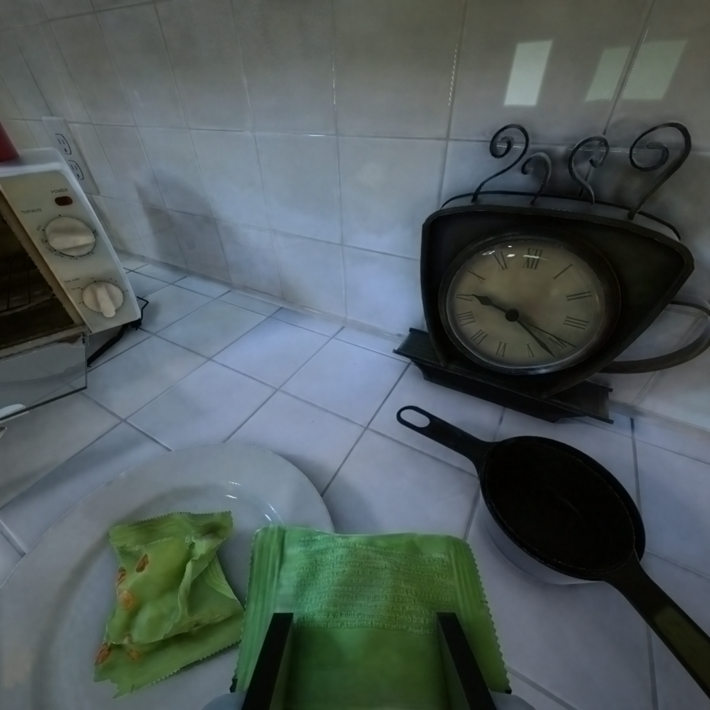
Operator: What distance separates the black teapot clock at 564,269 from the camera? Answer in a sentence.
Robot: The camera's distance to the black teapot clock at 564,269 comes out to 243 millimetres.
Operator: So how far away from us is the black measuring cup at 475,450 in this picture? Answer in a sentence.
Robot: In camera coordinates, the black measuring cup at 475,450 has a depth of 250 millimetres.
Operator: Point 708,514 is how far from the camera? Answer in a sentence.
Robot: The camera sees point 708,514 at a depth of 255 millimetres.
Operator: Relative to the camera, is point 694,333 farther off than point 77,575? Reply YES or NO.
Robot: YES
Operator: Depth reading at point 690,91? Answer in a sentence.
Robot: Relative to the camera, point 690,91 sits at a depth of 205 millimetres.
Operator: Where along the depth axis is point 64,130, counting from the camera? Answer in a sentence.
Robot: Along the camera's viewing axis, point 64,130 is 540 millimetres out.
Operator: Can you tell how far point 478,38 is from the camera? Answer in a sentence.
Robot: The distance from the camera to point 478,38 is 239 millimetres.
